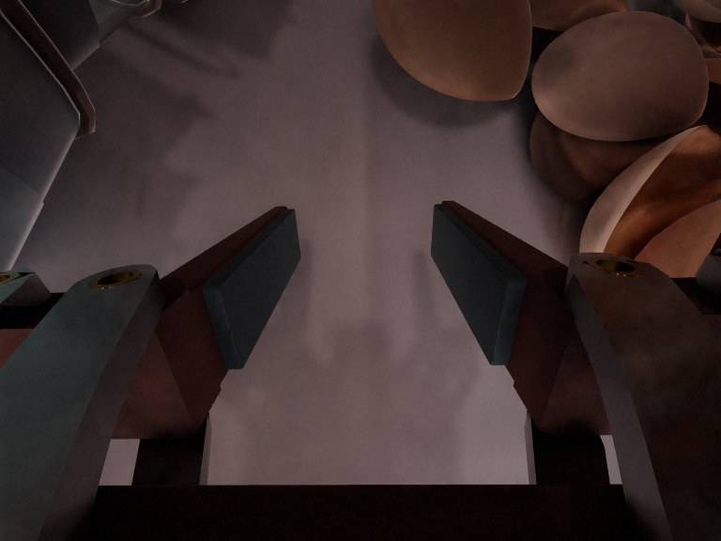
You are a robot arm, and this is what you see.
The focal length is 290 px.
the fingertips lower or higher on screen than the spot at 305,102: lower
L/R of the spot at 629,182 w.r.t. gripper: right
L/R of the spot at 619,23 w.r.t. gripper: right
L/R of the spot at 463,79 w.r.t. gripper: right
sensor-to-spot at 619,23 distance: 17 centimetres
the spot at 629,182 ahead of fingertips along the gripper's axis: 5 centimetres
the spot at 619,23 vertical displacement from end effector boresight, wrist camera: 9 centimetres up
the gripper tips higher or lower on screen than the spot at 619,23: lower
